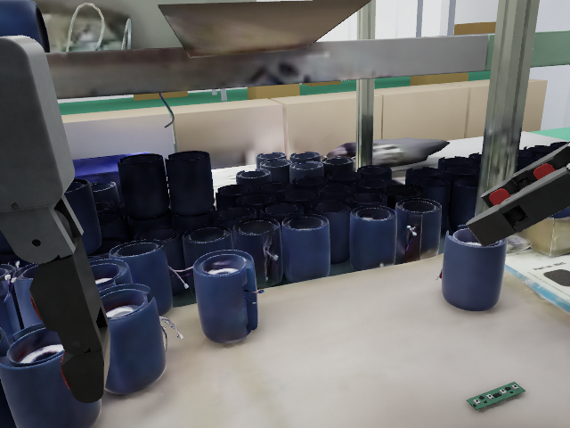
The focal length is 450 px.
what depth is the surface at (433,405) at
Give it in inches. Looking through the camera, the surface at (433,405) is about 21.0 in away.
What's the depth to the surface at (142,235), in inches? Along the camera's viewing axis, the surface at (142,235) is 32.7 in out.
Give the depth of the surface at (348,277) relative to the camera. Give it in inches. Measured from the camera, the surface at (348,277) is 32.6 in away.
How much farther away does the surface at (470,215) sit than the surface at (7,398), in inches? Measured from the camera, the surface at (470,215) sits behind the surface at (7,398) by 20.6 in.
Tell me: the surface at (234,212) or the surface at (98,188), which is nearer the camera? From the camera's viewpoint, the closer of the surface at (234,212) and the surface at (98,188) is the surface at (234,212).
